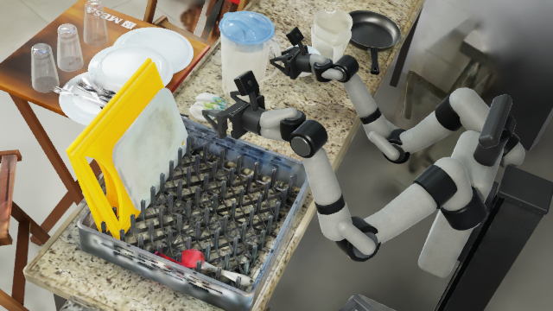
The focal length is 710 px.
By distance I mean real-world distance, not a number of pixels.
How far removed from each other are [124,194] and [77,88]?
539 millimetres

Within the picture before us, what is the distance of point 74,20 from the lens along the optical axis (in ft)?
8.185

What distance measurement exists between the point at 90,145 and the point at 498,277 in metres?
1.141

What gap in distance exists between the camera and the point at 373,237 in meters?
1.572

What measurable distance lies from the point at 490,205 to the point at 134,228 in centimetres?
92.6

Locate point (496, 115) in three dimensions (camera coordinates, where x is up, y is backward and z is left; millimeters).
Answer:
(94, -1663, -517)

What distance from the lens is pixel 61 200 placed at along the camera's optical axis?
2621 millimetres

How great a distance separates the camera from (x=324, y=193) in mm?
1495

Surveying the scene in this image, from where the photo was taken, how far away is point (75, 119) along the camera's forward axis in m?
2.142

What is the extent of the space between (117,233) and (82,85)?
60.1 centimetres

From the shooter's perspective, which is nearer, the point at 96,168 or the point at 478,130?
the point at 478,130

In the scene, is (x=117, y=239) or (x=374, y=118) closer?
(x=117, y=239)

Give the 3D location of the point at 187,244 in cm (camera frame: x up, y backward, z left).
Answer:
(-22.8, -181.8, 22.8)

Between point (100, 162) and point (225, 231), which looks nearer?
point (100, 162)

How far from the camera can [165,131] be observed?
6.533 ft

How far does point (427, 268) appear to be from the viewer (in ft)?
6.519

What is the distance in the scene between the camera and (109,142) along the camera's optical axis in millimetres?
1779
